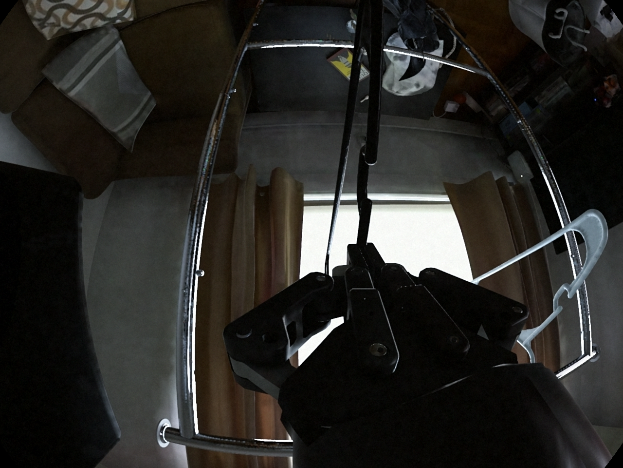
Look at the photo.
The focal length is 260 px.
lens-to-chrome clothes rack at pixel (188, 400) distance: 23 cm
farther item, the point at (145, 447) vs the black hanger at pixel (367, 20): the point at (145, 447)
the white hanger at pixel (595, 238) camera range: 14 cm
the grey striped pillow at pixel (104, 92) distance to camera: 77 cm
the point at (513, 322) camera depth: 8 cm
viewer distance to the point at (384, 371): 6 cm
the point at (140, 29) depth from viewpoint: 66 cm
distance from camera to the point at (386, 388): 6 cm
